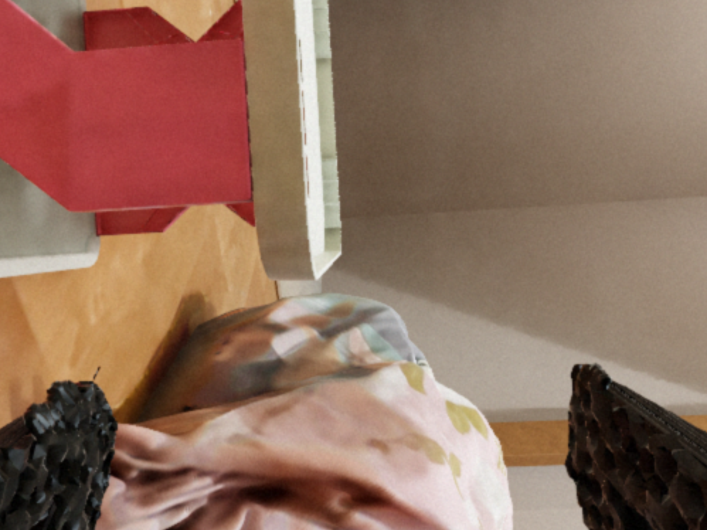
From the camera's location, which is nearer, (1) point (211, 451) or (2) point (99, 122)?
(2) point (99, 122)

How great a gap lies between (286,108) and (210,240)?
0.66 metres

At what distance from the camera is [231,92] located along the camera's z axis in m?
0.14

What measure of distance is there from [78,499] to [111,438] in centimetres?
1.4

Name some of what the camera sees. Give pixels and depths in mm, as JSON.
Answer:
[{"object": "mattress", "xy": [224, 362], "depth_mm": 539}]

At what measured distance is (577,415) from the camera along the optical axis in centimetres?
9.7

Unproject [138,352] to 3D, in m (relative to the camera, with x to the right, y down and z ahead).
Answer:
(-0.195, 0.079, 0.508)

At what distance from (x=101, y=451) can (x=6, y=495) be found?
28 mm

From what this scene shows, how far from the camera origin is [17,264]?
0.31 m

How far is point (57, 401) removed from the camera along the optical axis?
84 millimetres

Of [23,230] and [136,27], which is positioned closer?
[23,230]

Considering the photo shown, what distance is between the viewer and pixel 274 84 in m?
0.14

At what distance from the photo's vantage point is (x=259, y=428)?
429 millimetres

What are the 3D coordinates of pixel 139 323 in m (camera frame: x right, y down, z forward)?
(-0.197, 0.054, 0.514)

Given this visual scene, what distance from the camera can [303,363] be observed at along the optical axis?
550 millimetres

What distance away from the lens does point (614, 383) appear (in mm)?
91

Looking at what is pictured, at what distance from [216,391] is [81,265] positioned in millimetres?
166

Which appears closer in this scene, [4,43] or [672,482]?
[672,482]
